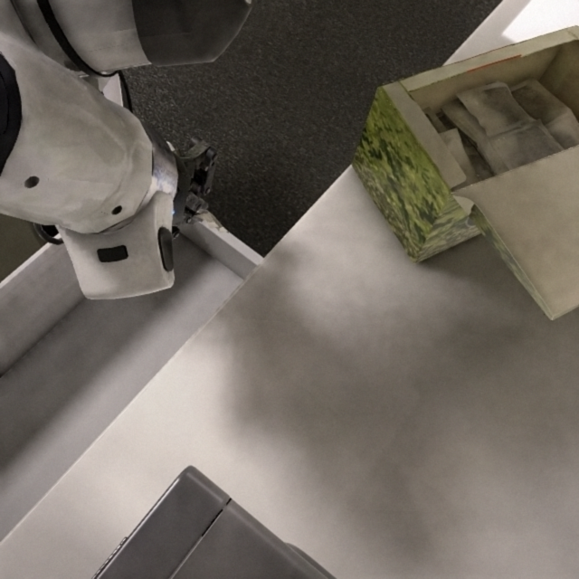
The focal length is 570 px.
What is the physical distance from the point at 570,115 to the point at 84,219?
1.759ft

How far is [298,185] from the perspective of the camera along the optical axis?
1717 millimetres

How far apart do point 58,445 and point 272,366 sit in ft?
0.99

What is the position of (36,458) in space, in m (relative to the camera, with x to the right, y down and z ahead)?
(-0.289, 0.193, 0.649)

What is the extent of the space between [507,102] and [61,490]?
57.9 cm

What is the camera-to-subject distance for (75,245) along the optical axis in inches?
15.39

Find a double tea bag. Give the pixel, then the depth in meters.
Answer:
[509,116], 0.605 meters

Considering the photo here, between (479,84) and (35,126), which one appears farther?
(479,84)

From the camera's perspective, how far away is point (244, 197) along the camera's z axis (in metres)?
1.68

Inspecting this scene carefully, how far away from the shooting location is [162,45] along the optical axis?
301mm

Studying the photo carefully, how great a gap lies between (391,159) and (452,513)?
33.3 centimetres

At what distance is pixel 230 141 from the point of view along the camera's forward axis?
175.5cm

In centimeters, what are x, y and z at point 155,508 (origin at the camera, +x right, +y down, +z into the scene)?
(-5.4, 8.9, 23.0)

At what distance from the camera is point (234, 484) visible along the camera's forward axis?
484 mm

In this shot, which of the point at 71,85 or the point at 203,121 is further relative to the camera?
the point at 203,121

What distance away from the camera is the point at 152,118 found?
5.752 feet

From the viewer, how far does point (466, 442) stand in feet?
1.72

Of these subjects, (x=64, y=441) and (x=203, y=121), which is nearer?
(x=64, y=441)
